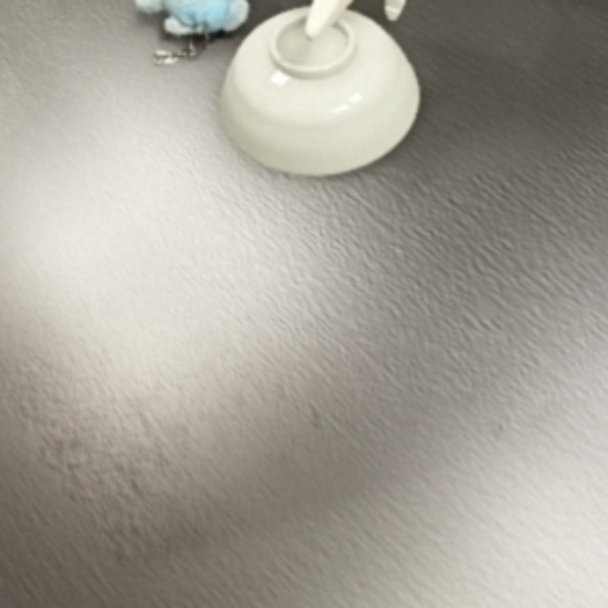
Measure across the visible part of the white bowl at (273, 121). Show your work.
Actual span: about 13.0 cm
Edges: (223, 91), (419, 91)
Span in pixels = 419 - 223 = 196 px
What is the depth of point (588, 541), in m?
0.282
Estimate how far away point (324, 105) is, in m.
0.387
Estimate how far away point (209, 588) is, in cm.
30.2
